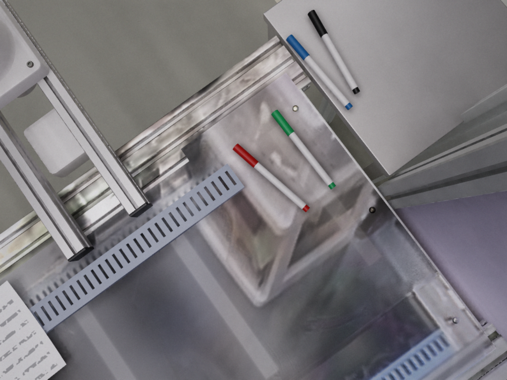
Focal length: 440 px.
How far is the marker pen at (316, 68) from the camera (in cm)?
64.8
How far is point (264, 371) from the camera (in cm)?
61.8
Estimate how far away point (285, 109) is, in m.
0.650
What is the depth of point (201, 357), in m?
0.624
